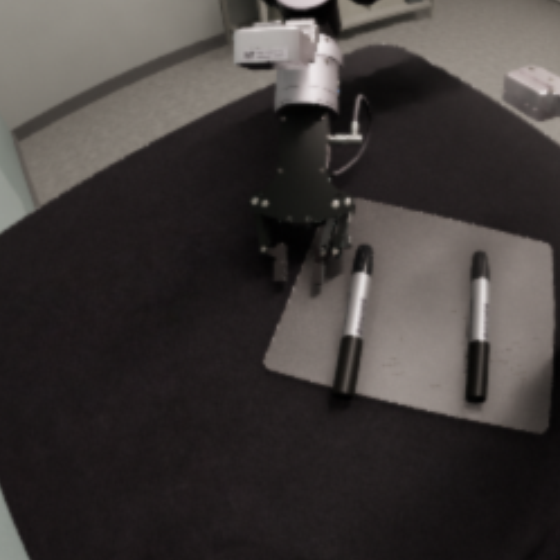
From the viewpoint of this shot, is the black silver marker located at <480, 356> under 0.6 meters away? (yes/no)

yes

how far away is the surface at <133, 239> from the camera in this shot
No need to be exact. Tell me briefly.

Approximately 0.42 meters.

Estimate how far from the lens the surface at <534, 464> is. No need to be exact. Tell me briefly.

Estimated at 0.27 meters.

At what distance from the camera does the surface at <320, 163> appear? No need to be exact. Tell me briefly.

That's 0.35 meters.

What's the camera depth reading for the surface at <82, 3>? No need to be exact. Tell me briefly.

1.57 meters from the camera.

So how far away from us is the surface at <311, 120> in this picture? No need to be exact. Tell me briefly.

0.36 meters, roughly.

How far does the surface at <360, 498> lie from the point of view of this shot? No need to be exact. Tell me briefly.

The surface at <360, 498> sits about 0.27 meters away.

